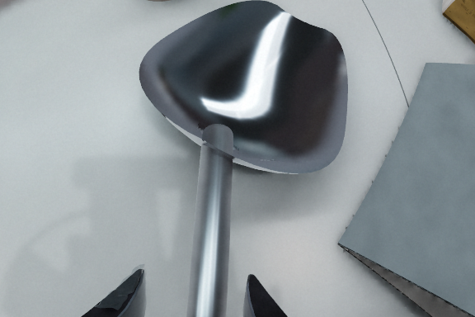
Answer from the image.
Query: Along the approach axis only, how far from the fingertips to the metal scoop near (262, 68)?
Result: 13.7 cm
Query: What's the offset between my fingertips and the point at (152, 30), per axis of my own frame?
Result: left by 5.0 cm; up by 11.0 cm; forward by 16.1 cm
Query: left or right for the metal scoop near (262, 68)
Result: right
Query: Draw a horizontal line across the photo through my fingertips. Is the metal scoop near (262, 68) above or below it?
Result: above
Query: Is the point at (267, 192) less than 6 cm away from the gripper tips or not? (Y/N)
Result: N
